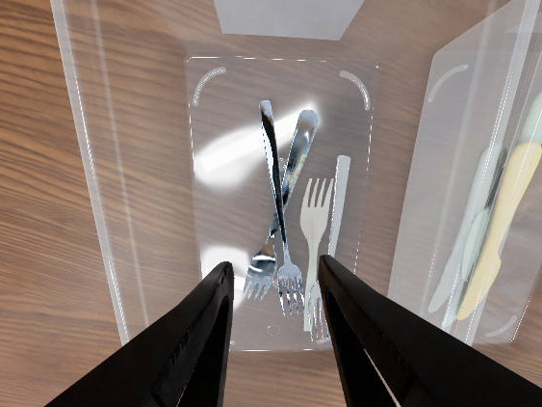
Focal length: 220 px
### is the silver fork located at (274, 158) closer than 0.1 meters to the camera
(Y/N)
N.

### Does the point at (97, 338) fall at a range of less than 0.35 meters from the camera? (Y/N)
Y.

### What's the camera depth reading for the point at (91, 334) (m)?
It's 0.238 meters away.

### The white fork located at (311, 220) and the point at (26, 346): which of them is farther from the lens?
The point at (26, 346) is the more distant one.

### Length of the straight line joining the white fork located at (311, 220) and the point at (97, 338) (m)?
~0.265 meters

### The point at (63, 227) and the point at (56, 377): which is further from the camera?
The point at (56, 377).

